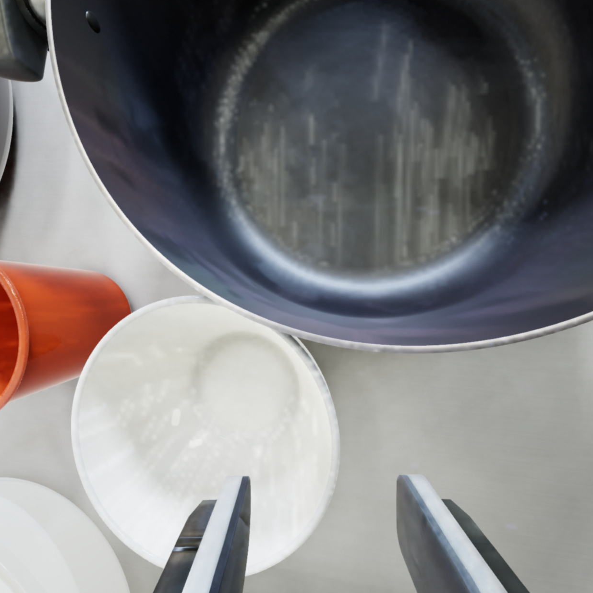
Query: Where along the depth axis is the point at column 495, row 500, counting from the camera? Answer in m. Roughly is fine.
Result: approx. 0.18m
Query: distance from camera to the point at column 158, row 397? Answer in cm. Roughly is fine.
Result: approx. 18cm
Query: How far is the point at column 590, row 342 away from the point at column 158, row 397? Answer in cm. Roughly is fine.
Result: approx. 27cm
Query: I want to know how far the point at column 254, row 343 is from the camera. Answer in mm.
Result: approx. 192mm
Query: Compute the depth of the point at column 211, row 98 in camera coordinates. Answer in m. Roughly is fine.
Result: approx. 0.19m
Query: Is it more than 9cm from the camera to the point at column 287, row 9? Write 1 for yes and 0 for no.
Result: 1
